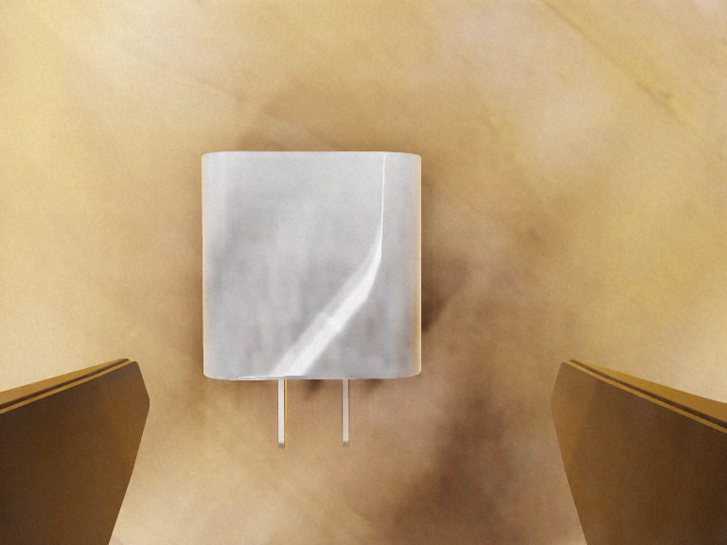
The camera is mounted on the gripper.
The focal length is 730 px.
Figure out the depth difference between the white charging adapter at pixel (323, 255) and the closer point (66, 530)
Answer in millimeters. Digits only.
40
Report the depth value at point (350, 271). Answer in millimeters. Digits only.
133
How much distance separates the camera from point (186, 1)? Answer in millimeters. Digits only.
159
what depth is point (527, 26) at
Answer in millimeters. Digits only.
162
From the camera's point of view, is point (422, 160) or point (59, 526) farther away?
point (422, 160)
